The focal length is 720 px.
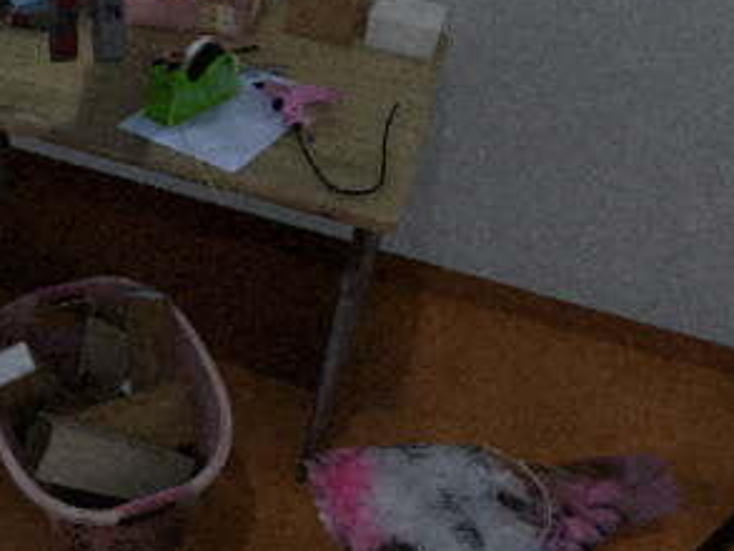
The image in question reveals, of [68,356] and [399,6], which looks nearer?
[68,356]

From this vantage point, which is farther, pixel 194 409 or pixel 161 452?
pixel 194 409

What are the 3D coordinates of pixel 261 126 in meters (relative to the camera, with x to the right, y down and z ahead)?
(-0.166, -0.236, 1.113)

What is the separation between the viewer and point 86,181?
2.081 meters

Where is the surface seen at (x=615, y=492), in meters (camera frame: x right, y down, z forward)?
(0.537, 0.470, 1.449)

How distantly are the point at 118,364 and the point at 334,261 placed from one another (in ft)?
3.029

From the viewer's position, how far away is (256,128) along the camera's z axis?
110.5 cm

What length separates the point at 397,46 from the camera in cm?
142.8

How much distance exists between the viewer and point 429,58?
1432 mm

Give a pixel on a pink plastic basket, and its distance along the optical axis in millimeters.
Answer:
(184, 346), 1186 millimeters

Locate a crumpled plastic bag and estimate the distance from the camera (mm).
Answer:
(482, 534), 1291 mm

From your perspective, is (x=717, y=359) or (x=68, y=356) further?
(x=717, y=359)

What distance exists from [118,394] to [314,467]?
1.341 feet

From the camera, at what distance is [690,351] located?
2.024 m

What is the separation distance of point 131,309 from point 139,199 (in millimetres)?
984

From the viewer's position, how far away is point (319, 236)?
79.99 inches

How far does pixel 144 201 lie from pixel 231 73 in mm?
1060

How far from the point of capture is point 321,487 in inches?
53.75

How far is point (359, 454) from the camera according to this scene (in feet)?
4.702
